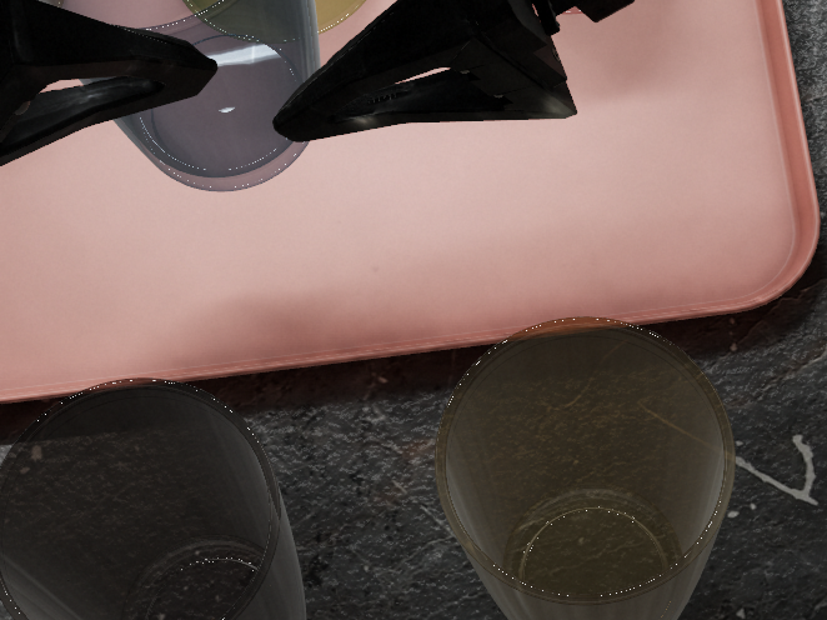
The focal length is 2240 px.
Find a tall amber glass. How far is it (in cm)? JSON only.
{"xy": [609, 480], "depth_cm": 75.6}
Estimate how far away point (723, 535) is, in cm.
76.3
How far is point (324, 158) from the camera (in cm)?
82.2
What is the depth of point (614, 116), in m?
0.820
